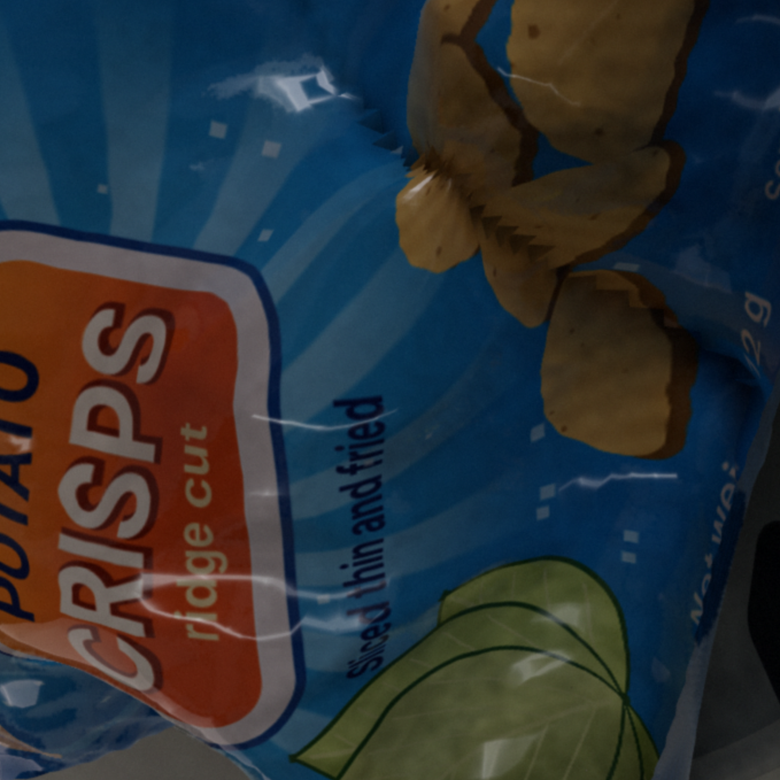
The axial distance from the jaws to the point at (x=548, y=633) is 0.010m.
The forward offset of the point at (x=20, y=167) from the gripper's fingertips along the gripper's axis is 0.016m.
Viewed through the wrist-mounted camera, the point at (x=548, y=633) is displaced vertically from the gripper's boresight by 0.009m down.
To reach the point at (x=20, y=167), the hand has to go left.
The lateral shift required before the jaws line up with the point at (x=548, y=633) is 0.025m to the right.
